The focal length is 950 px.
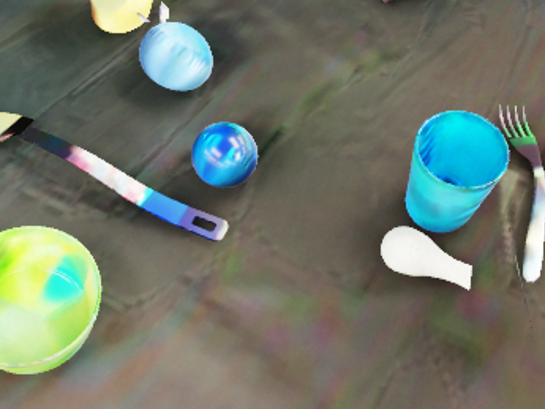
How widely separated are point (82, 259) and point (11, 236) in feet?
0.196

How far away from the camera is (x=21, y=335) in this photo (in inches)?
29.71

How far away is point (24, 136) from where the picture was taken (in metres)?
0.825

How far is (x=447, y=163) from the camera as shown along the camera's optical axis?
829 millimetres

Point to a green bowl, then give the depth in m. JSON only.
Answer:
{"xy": [16, 316], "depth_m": 0.762}

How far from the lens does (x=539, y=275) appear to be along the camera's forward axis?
0.804m

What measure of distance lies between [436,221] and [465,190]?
6.4 centimetres

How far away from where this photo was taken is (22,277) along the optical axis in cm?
78.0

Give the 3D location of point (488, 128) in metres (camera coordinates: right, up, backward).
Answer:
(0.175, 0.061, -0.777)

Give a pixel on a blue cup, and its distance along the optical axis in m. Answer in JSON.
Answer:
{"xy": [474, 153], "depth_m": 0.806}

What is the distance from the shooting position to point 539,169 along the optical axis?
847mm

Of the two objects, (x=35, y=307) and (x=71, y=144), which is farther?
(x=71, y=144)

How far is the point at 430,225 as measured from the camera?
2.652ft

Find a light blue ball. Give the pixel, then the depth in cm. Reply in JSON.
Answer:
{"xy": [176, 60], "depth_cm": 84.1}

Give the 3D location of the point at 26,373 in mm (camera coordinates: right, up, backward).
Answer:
(-189, -129, -729)

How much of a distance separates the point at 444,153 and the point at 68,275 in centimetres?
33.3

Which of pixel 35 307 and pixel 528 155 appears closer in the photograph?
pixel 35 307

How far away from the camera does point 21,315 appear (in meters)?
0.763

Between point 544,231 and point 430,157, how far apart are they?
0.115 m

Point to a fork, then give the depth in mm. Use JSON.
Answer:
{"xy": [537, 237], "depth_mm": 818}

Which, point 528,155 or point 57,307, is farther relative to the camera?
point 528,155
